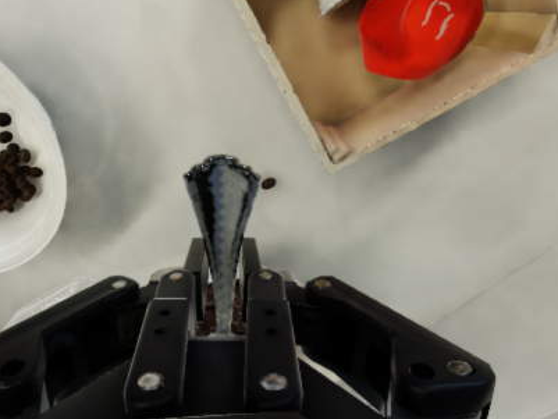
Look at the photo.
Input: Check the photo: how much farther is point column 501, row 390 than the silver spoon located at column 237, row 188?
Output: 0.164m
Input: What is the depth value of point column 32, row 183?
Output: 0.277m
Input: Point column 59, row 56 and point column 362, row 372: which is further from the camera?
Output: Point column 59, row 56
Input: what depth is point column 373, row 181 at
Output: 0.309m
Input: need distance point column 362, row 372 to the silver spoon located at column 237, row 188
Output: 0.068m
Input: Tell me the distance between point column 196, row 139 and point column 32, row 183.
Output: 0.123m
